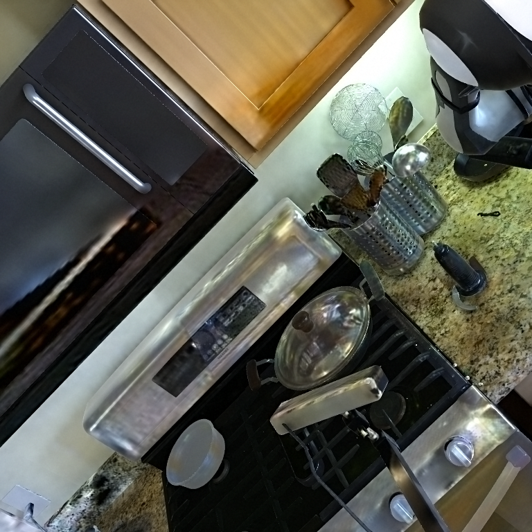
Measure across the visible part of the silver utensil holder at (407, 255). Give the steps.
Real size ~ 11.7 cm
Edge pixels: (365, 252), (401, 216)
Size in the image = sqrt((401 - 365)**2 + (252 - 216)**2) = 51 px
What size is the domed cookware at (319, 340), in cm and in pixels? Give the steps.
Real size ~ 27.0 cm
Edge pixels: (279, 381), (364, 295)
Size in the image = sqrt((364 - 279)**2 + (381 - 295)**2) = 121 px
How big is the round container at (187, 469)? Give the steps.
Real size ~ 15.5 cm
Edge pixels: (181, 485), (212, 424)
Size in the image = sqrt((212 - 181)**2 + (485 - 424)**2) = 68 px
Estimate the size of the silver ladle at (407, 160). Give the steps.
Real size ~ 8.3 cm
Edge pixels: (394, 173), (423, 145)
Size in the image = sqrt((423 - 394)**2 + (173 - 145)**2) = 40 px
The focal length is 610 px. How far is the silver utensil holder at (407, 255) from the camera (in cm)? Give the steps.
Depth = focal length * real size / size in the image = 610 * 11.7 / 51 = 139.9 cm
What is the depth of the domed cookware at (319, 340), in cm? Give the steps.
Depth = focal length * real size / size in the image = 610 * 27.0 / 121 = 136.1 cm
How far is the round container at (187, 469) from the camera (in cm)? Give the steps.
Depth = focal length * real size / size in the image = 610 * 15.5 / 68 = 139.0 cm
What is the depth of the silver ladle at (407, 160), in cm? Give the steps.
Depth = focal length * real size / size in the image = 610 * 8.3 / 40 = 126.6 cm
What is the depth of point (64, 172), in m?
1.014
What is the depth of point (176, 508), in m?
1.508
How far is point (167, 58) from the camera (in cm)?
105.5
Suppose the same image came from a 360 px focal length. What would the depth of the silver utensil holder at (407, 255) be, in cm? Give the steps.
Depth = focal length * real size / size in the image = 360 * 11.7 / 51 = 82.6 cm
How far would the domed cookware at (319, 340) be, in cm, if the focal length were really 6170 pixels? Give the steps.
Depth = focal length * real size / size in the image = 6170 * 27.0 / 121 = 1376.8 cm
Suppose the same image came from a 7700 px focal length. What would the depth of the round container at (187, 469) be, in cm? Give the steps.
Depth = focal length * real size / size in the image = 7700 * 15.5 / 68 = 1755.1 cm
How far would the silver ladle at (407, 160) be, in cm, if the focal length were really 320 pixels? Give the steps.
Depth = focal length * real size / size in the image = 320 * 8.3 / 40 = 66.4 cm
